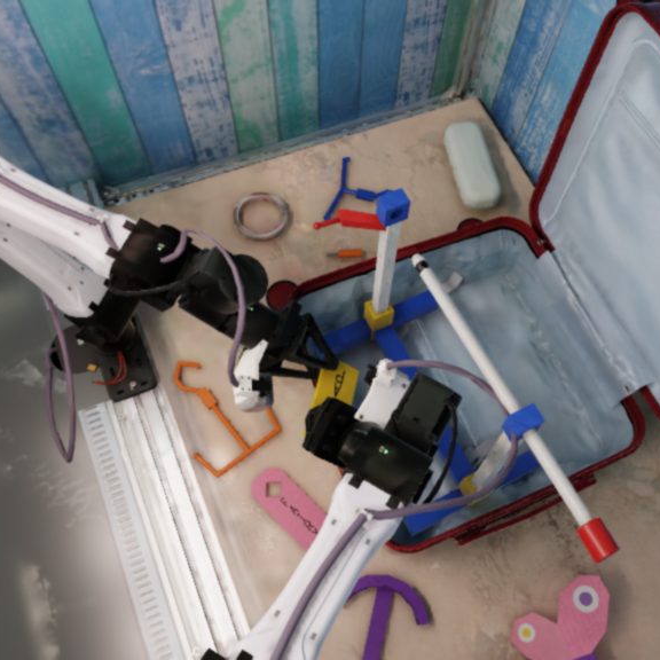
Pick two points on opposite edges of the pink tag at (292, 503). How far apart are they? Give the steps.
Actual size ≈ 5.3 cm
Endpoints: (276, 520), (303, 492)
Size in pixels = sqrt((303 - 276)^2 + (520 - 492)^2) = 39 px
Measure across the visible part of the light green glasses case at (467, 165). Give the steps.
Actual size ≈ 7.2 cm
Endpoints: (452, 171), (490, 159)
Size in pixels = sqrt((490 - 452)^2 + (171 - 159)^2) = 40 px
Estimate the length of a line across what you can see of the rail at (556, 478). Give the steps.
Actual size ≈ 14.2 cm
Endpoints: (526, 432), (609, 556)
Size in pixels = sqrt((609 - 526)^2 + (556 - 432)^2) = 149 px
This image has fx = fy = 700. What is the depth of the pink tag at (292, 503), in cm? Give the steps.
Distance = focal length * actual size / size in pixels = 700 * 5.3 / 39 = 95.1 cm
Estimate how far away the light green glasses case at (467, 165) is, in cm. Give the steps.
Distance = focal length * actual size / size in pixels = 700 * 7.2 / 40 = 126.0 cm
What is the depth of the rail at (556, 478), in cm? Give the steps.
Distance = focal length * actual size / size in pixels = 700 * 14.2 / 149 = 66.7 cm
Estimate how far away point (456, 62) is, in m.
1.381
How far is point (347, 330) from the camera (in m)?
1.086
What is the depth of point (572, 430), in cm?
110.0
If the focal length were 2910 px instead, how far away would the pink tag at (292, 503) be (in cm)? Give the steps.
Distance = focal length * actual size / size in pixels = 2910 * 5.3 / 39 = 395.5 cm
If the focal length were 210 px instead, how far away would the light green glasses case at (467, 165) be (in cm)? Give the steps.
Distance = focal length * actual size / size in pixels = 210 * 7.2 / 40 = 37.8 cm
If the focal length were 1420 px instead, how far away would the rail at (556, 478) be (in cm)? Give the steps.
Distance = focal length * actual size / size in pixels = 1420 * 14.2 / 149 = 135.3 cm
